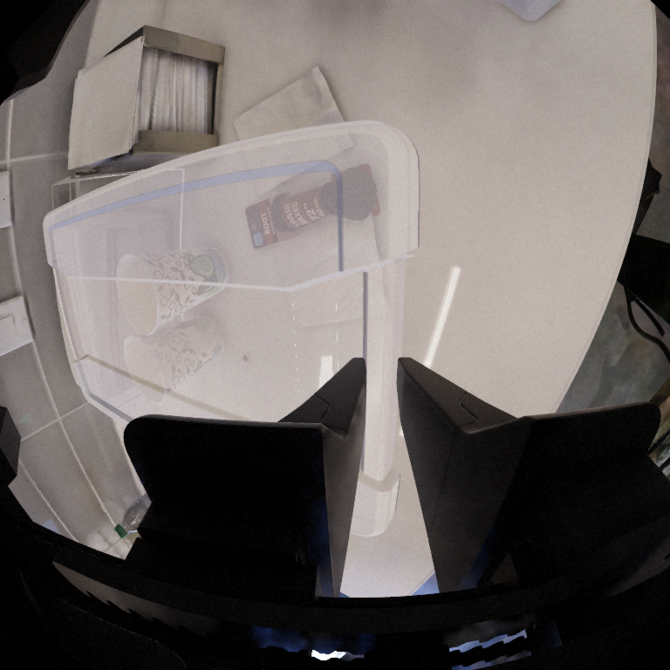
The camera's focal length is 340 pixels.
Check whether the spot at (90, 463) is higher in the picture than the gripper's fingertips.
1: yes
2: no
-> 2
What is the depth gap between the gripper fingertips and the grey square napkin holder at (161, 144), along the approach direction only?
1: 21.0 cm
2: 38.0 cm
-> 1
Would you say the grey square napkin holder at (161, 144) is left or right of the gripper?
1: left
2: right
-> 1
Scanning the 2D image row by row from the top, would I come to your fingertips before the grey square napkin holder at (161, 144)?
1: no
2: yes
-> 1
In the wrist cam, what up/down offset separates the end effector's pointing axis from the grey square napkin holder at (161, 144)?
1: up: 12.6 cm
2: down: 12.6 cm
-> 1
